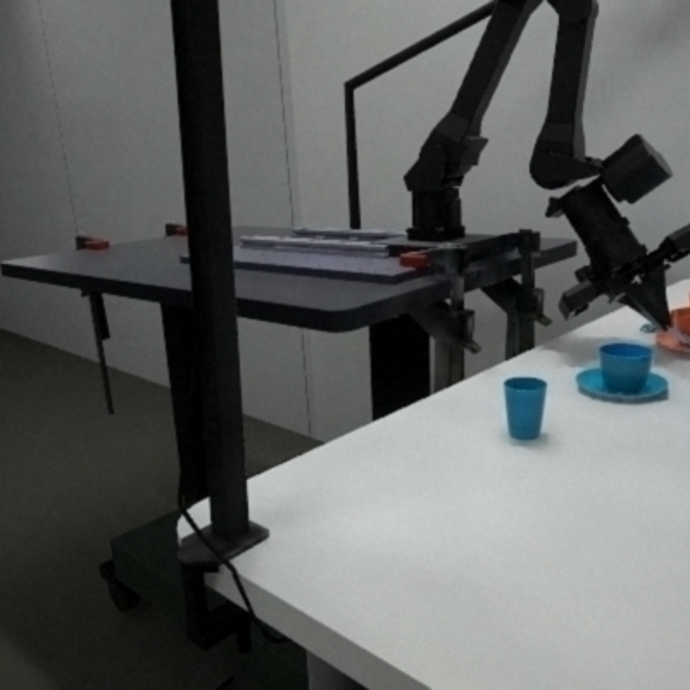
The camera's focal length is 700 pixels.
(1) Is the blue cup seen at (x=528, y=421) or the blue saucer seen at (x=585, y=380) the nearer one?
a) the blue saucer
b) the blue cup
Solution: b)
(2) Does the blue mug surpass 3 cm in width?
a) No
b) Yes
Solution: b)
(3) Depth reading at the blue mug?
a) 47 cm
b) 76 cm
c) 122 cm
Solution: b)
